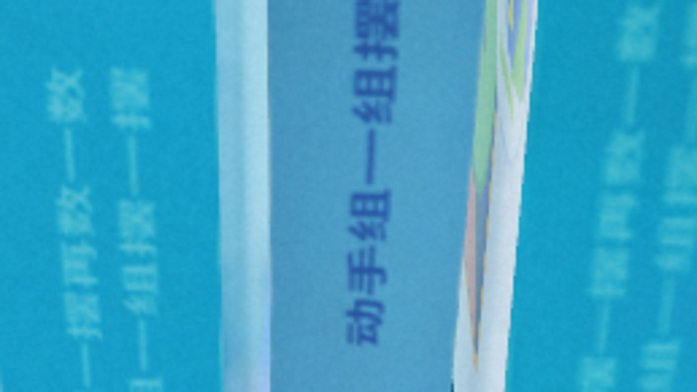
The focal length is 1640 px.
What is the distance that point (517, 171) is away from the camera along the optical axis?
17.7 cm

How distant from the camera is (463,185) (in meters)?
0.206

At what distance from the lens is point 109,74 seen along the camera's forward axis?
0.546ft

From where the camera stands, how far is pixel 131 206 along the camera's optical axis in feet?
0.572

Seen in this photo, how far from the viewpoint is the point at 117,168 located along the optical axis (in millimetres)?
172

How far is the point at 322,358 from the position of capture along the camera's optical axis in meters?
0.224

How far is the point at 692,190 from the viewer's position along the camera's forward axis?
173 millimetres

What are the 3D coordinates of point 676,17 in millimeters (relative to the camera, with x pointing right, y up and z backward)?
(32, 18, -164)

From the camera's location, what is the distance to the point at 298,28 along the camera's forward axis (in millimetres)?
192

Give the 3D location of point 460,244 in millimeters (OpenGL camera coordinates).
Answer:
(14, -6, -211)

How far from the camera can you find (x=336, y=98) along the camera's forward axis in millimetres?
198

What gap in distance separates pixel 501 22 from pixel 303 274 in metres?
0.042

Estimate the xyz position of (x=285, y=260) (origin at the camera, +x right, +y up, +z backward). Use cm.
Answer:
(-0.8, -0.8, -21.4)
